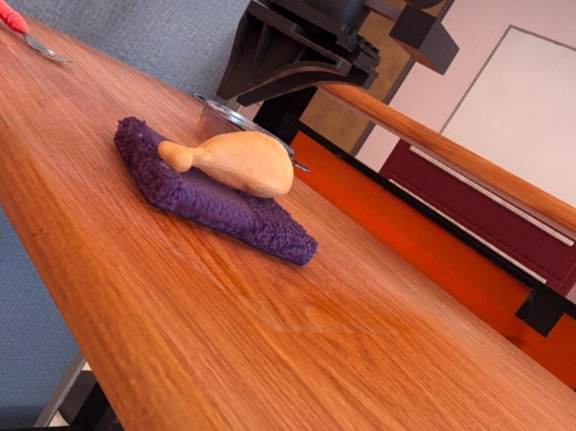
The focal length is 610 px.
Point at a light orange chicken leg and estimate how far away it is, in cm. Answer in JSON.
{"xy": [261, 168], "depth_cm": 34.0}
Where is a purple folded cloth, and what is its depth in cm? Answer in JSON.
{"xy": [255, 229], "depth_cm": 31.7}
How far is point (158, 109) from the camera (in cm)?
57.0
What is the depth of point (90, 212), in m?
0.24
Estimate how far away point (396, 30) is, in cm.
43.1
